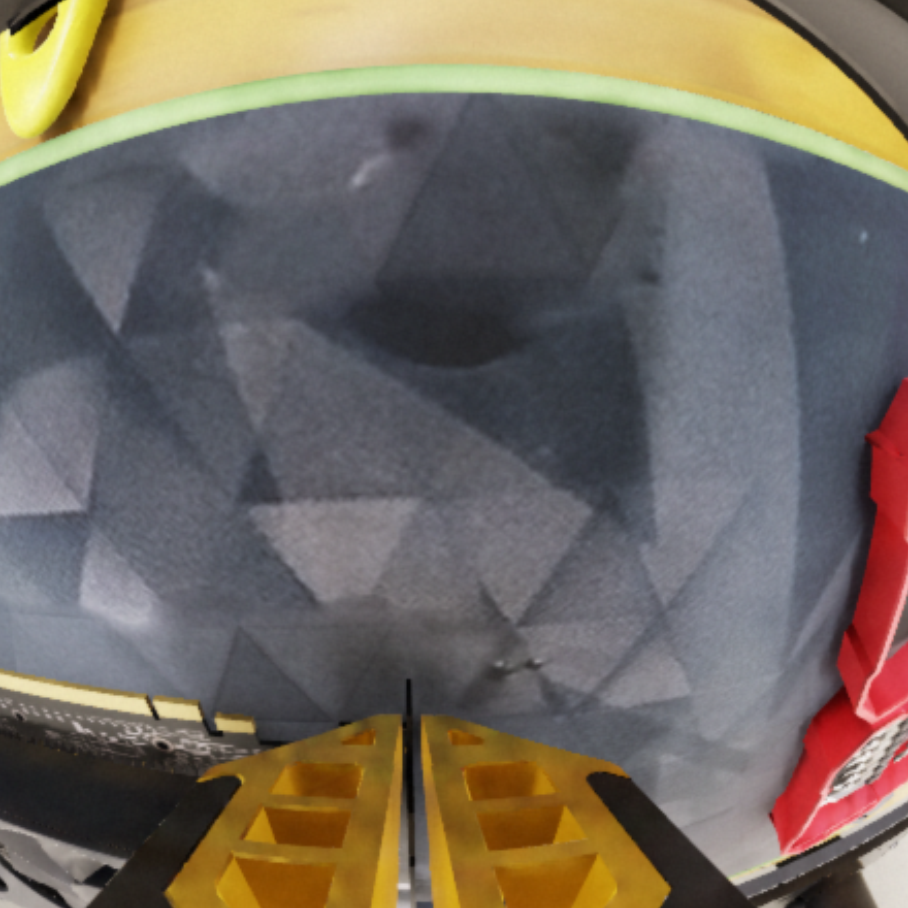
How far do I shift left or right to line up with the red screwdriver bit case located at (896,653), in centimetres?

14.4 cm to the right.

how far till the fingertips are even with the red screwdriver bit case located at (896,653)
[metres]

0.008 m.

